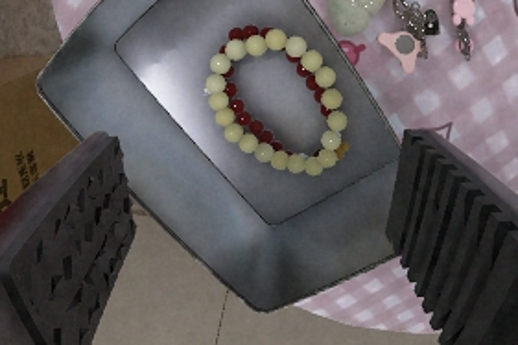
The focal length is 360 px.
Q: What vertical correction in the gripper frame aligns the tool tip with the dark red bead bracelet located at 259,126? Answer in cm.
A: 2.5 centimetres down
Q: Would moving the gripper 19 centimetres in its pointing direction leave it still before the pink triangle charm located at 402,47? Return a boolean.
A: false
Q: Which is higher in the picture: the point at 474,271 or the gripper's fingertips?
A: the gripper's fingertips
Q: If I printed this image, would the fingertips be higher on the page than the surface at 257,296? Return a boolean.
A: true
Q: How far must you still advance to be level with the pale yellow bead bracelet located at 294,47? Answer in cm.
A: approx. 9.7 centimetres
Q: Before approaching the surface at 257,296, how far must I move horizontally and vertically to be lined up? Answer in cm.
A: 0.3 centimetres to the left, then 9.7 centimetres down
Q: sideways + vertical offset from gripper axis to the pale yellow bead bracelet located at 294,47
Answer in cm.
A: 1.6 centimetres to the right, then 1.6 centimetres up
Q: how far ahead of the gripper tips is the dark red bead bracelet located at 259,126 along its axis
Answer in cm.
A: approx. 11.1 centimetres
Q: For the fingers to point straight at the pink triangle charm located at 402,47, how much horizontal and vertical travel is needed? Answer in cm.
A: 6.9 centimetres to the right, then 1.8 centimetres up
